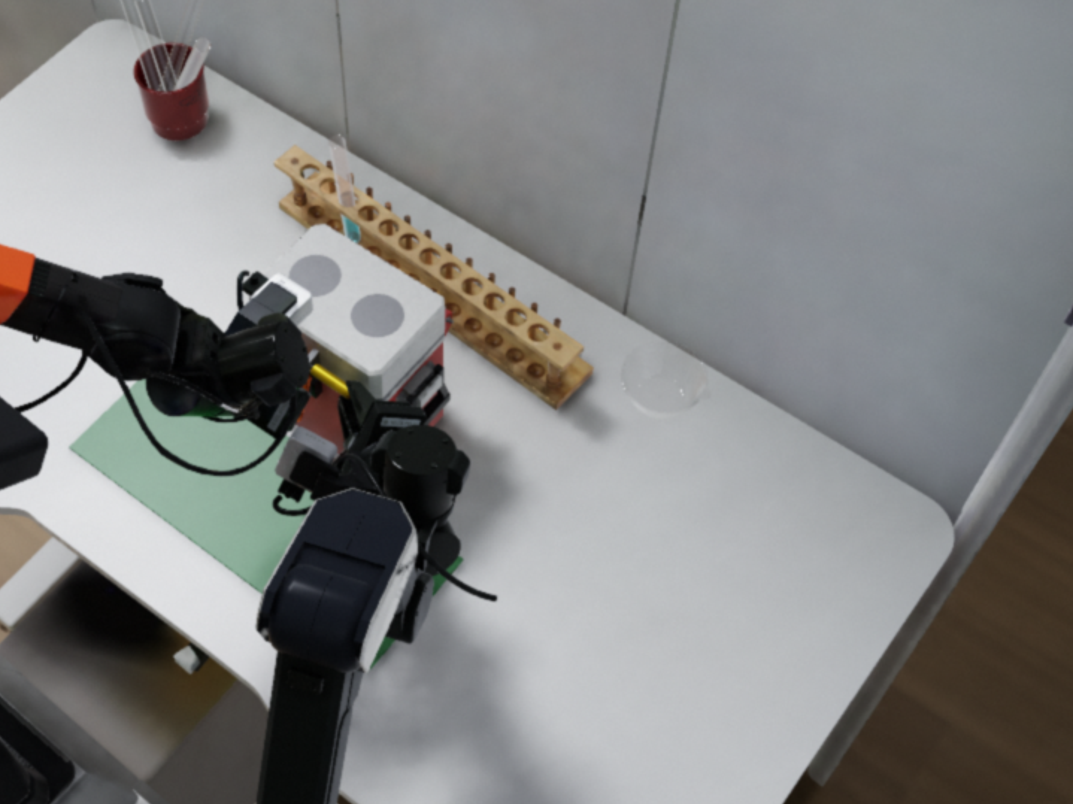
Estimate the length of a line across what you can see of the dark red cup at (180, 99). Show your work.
Physical span ~ 7.9 cm
Opposite edges: (141, 99), (208, 99)
Apparent span = 208 - 141 = 67 px
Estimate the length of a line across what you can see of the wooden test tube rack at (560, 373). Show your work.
Physical span ~ 41.4 cm
Opposite edges: (276, 159), (583, 383)
Apparent span = sqrt((583 - 276)**2 + (383 - 159)**2) = 380 px
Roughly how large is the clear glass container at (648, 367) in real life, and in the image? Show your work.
Physical span ~ 8.3 cm
Opposite edges: (629, 398), (699, 357)
Apparent span = sqrt((699 - 629)**2 + (398 - 357)**2) = 81 px
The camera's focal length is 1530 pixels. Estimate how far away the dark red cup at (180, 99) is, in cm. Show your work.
Depth = focal length * physical span / apparent span = 1530 * 7.9 / 67 = 180.4 cm
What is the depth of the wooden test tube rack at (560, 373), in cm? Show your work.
Depth = focal length * physical span / apparent span = 1530 * 41.4 / 380 = 166.7 cm
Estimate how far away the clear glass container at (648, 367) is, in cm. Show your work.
Depth = focal length * physical span / apparent span = 1530 * 8.3 / 81 = 156.8 cm
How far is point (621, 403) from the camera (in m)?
1.60
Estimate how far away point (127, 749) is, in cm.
161.6
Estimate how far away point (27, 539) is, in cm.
238.8
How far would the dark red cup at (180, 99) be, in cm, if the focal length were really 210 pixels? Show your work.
Depth = focal length * physical span / apparent span = 210 * 7.9 / 67 = 24.8 cm
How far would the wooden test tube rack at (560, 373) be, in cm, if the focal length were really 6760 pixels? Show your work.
Depth = focal length * physical span / apparent span = 6760 * 41.4 / 380 = 736.5 cm
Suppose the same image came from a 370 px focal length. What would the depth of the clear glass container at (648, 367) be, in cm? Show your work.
Depth = focal length * physical span / apparent span = 370 * 8.3 / 81 = 37.9 cm
